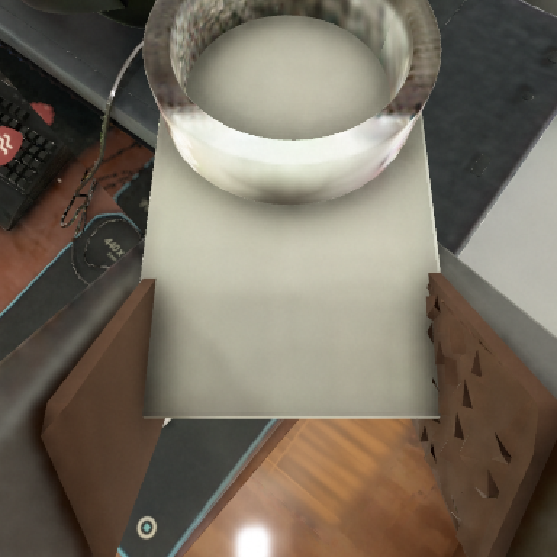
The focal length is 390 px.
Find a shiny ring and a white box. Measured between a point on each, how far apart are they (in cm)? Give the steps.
Shiny ring: at (264, 174), depth ≈ 5.5 cm
White box: at (344, 305), depth ≈ 5.9 cm
Offset in the image plane ≈ 2.2 cm
Depth offset = 5.9 − 5.5 = 0.4 cm
Distance = √(offset in the image plane² + depth offset²) = √(2.2² + 0.4²) = 2.2 cm
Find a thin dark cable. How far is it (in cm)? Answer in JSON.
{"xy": [113, 93], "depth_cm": 20.0}
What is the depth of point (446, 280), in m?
0.06
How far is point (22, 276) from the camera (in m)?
0.65
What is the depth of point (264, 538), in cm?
117.2
